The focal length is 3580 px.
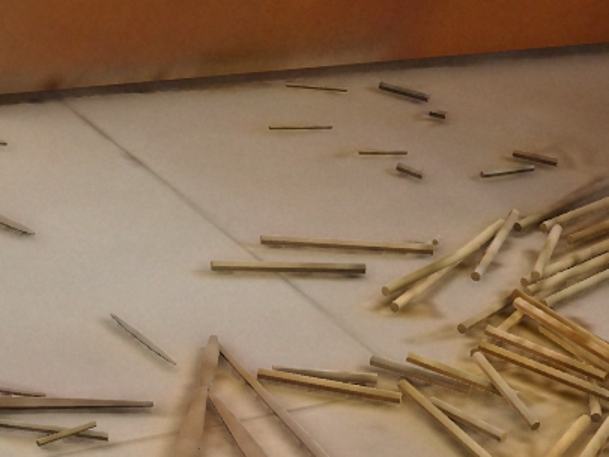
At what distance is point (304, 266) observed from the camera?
2.29 meters

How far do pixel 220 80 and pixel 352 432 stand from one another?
0.53 m

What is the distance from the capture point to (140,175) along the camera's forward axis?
2.40 m

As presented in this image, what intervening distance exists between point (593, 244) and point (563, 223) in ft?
0.10

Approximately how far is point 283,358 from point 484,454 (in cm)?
16.7

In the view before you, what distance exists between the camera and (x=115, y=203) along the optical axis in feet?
7.72

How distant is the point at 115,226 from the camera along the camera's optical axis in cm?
232.2

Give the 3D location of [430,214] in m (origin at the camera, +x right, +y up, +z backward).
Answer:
(0.085, 0.010, -2.394)

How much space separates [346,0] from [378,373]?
0.47m

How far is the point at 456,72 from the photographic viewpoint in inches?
103.48

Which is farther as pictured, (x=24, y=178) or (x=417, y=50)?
(x=417, y=50)

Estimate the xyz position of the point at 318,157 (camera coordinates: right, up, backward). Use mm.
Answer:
(9, 49, -2460)

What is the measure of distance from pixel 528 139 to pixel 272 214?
24.9cm

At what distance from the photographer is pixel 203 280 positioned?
226.3cm

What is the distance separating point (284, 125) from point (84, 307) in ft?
1.09

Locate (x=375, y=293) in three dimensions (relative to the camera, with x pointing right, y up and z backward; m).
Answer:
(0.045, -0.042, -2.272)

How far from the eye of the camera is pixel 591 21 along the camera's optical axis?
2679mm

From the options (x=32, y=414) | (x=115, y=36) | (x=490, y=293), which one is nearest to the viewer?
(x=32, y=414)

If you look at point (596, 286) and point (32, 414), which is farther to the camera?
point (596, 286)

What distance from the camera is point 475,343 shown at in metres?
2.22

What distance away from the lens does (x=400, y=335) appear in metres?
2.22

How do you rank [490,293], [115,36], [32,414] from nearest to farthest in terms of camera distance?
[32,414] < [490,293] < [115,36]
